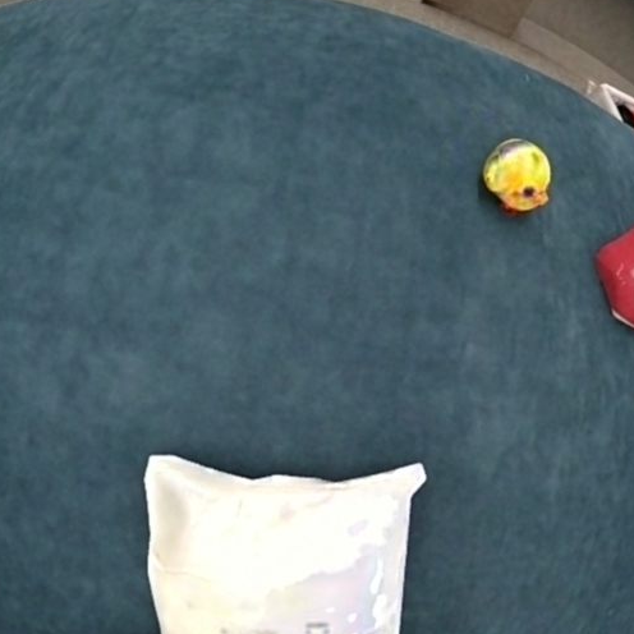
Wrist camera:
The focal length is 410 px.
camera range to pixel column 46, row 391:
0.150 m.
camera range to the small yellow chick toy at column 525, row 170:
0.172 m.
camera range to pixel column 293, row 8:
0.229 m.
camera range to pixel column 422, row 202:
0.195 m.
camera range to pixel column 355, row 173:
0.195 m.
